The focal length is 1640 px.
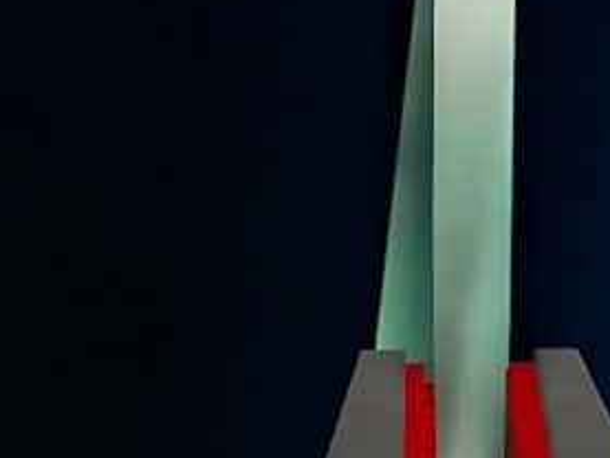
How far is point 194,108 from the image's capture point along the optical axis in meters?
0.199

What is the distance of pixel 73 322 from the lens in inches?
8.17

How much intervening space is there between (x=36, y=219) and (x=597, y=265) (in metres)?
0.070

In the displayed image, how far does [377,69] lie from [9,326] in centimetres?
5.6

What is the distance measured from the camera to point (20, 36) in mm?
197

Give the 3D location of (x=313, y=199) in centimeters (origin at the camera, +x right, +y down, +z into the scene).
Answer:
(0.1, -0.4, 20.2)

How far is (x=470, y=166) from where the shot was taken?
0.161 m

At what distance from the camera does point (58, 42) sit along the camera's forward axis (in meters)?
0.197

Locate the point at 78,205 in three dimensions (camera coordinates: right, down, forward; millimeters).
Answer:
(-28, -3, 203)

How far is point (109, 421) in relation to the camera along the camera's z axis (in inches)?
8.33

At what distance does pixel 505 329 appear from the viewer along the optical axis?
16.6 cm

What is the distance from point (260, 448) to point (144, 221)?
3.4 cm

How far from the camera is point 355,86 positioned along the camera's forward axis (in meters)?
0.197

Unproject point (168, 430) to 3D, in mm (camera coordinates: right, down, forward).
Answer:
(-17, 26, 212)

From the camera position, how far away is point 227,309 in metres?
0.206
